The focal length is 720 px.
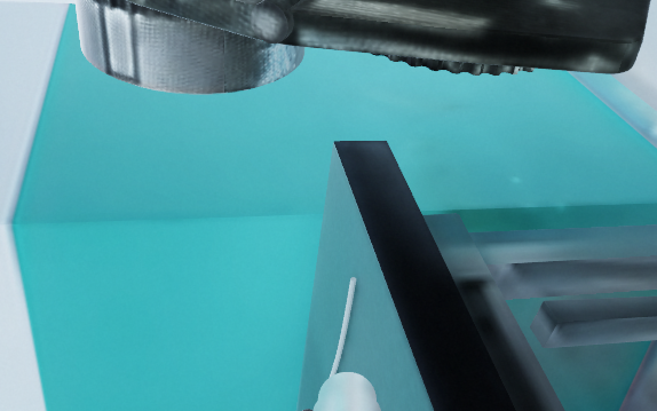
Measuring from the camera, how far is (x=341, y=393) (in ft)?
0.650

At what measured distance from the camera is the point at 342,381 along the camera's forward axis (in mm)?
210

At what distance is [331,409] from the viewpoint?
189 mm

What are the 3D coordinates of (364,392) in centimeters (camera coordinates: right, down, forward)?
(1.0, 5.3, 20.2)

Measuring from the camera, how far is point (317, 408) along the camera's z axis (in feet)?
0.649

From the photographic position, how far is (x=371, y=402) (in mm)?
198

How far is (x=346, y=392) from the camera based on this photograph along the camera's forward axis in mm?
199

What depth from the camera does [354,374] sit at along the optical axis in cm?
21.7

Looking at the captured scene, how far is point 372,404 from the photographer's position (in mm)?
197

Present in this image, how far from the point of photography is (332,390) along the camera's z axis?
0.202m

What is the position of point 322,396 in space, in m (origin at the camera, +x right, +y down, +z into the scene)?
(-0.002, 0.054, 0.203)
